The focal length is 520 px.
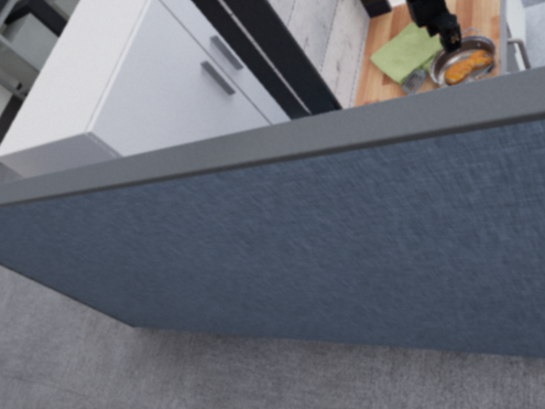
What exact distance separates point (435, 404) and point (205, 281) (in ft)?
1.890

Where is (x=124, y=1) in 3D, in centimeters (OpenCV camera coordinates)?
(-40.8, -56.1, 142.8)

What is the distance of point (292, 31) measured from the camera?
0.804 metres

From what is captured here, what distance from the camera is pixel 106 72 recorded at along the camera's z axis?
1.256 metres

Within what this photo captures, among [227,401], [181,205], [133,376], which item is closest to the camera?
[181,205]

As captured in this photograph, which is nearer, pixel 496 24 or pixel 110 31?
pixel 496 24

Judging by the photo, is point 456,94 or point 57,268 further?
point 57,268

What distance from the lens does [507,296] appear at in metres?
0.864

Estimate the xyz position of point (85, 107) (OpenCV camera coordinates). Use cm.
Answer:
(-44.3, -22.9, 122.0)

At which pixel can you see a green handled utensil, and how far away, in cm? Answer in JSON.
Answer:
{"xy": [422, 72], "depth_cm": 88.8}

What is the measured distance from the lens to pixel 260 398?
1415 mm

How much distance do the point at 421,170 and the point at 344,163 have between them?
0.289 feet

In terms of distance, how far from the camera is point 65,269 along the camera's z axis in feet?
4.424

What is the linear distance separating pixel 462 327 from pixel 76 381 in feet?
4.565

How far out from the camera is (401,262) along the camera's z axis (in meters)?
0.841

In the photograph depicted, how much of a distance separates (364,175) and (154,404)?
4.116ft

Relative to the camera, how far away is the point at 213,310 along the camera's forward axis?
4.507 ft

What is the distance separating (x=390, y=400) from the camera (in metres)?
1.229
